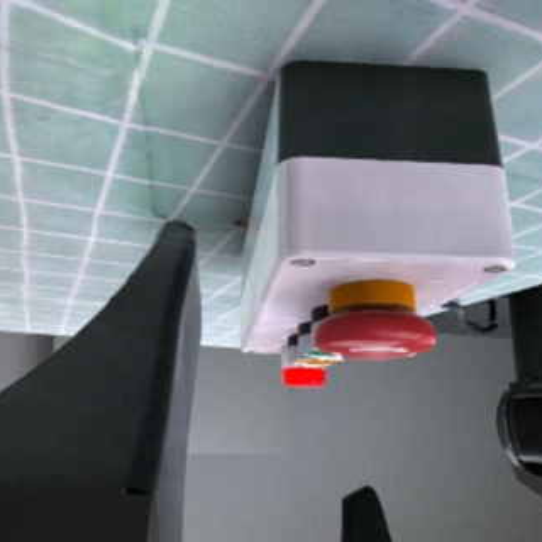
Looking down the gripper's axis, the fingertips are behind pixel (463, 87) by 0.069 m.
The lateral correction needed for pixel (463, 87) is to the right.
